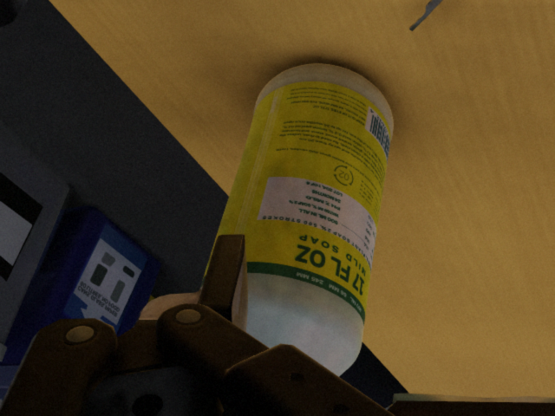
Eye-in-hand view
Quick one: depth of the spot at pixel 539,284? Answer in a sentence.
Answer: The spot at pixel 539,284 is at a depth of 410 mm.
Quick one: depth of the spot at pixel 466,237? Answer in a sentence.
Answer: The spot at pixel 466,237 is at a depth of 382 mm.
Quick one: depth of the spot at pixel 368,53? Answer in a sentence.
Answer: The spot at pixel 368,53 is at a depth of 278 mm.
Quick one: depth of the spot at pixel 140,35? Answer in a sentence.
Answer: The spot at pixel 140,35 is at a depth of 298 mm.
Quick one: depth of the spot at pixel 348,56? Answer in a sentence.
Answer: The spot at pixel 348,56 is at a depth of 282 mm.
Quick one: depth of the spot at pixel 507,107? Answer in a sentence.
Answer: The spot at pixel 507,107 is at a depth of 287 mm.
